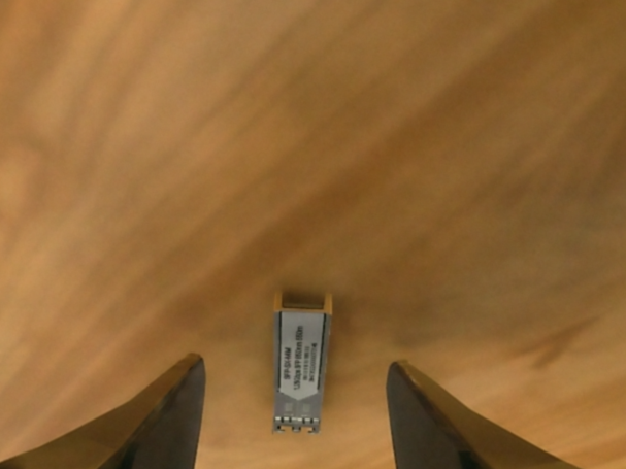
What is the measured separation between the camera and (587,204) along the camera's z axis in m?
0.121

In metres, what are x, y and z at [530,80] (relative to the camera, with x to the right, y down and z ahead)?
(0.037, -0.026, 0.102)

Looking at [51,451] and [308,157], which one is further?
[308,157]

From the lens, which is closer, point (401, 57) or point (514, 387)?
point (401, 57)

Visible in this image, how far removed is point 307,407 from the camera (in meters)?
0.161

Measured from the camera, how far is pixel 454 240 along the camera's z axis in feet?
0.423

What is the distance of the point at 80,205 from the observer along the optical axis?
0.123 meters

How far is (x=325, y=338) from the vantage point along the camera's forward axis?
140 mm

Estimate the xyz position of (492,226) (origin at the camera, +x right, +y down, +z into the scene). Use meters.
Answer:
(0.037, -0.002, 0.126)

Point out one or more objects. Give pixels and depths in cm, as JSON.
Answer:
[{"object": "transceiver module", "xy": [309, 360], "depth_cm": 14.7}]

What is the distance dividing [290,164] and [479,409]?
106 millimetres

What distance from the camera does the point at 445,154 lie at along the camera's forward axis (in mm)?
113

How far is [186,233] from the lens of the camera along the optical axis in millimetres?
129

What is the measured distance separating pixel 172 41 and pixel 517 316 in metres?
0.102

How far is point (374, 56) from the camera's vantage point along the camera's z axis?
0.099 meters

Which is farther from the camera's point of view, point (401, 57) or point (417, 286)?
point (417, 286)

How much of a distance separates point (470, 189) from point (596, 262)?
0.037 m

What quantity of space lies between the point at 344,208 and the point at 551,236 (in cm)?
4.4
